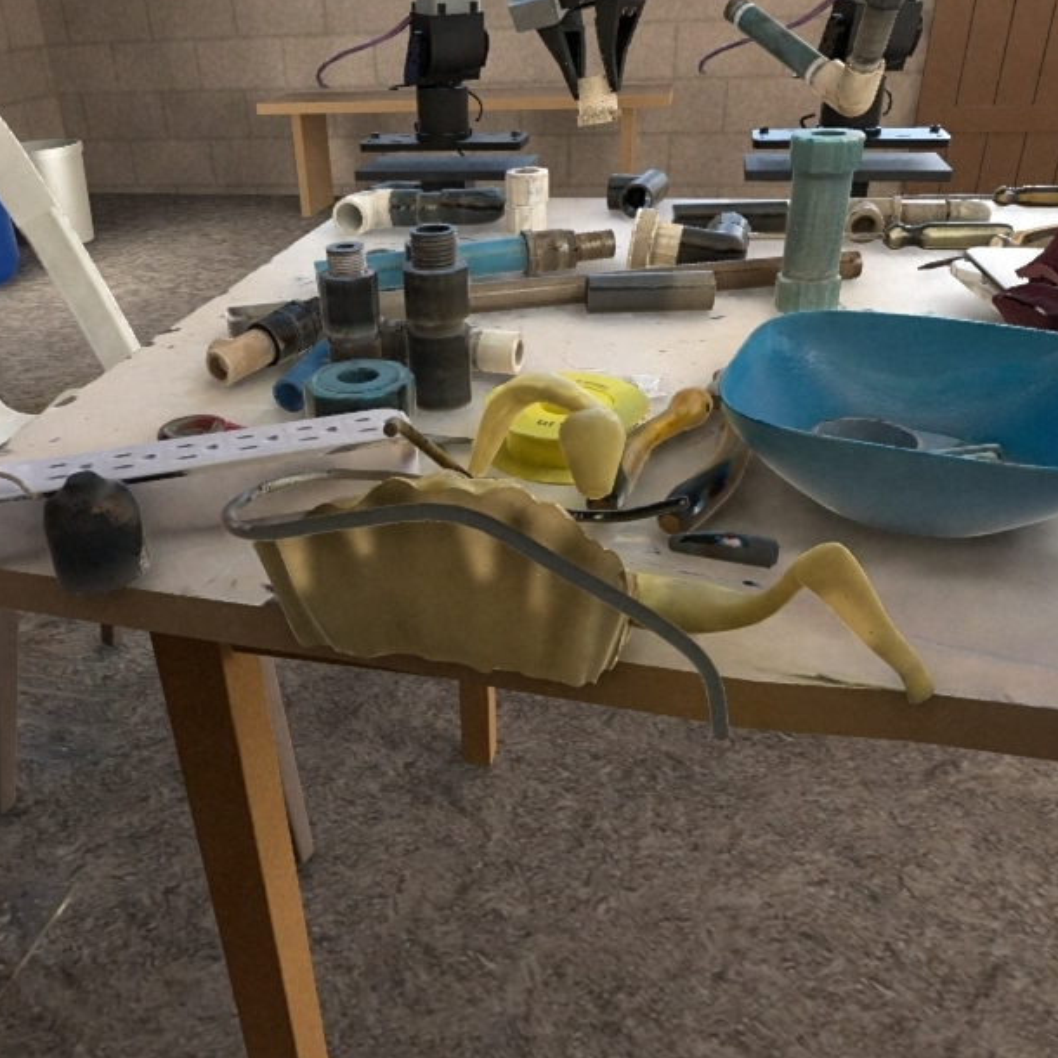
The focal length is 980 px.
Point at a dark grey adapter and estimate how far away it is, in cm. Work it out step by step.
Location: (425, 269)
Opposite edges: (432, 224), (443, 412)
Size in the image = √((443 − 432)² + (412 − 224)²) = 188 px
True size ≈ 10.3 cm
Distance = focal length × true size ÷ size in the image = 980 × 10.3 ÷ 188 = 53.7 cm
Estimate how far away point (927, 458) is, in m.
0.366
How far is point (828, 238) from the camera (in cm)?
64.2
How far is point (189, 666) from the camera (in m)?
0.505
